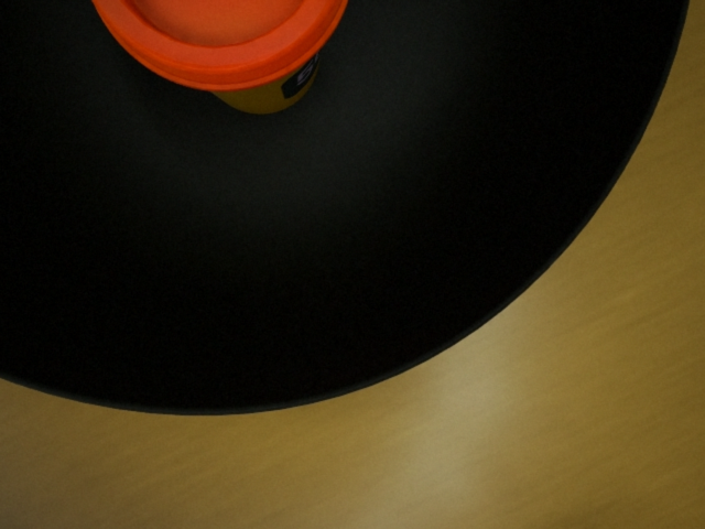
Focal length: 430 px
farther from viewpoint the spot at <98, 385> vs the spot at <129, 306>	The spot at <129, 306>
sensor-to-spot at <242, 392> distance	8.1 centimetres
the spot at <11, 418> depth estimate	14.2 centimetres
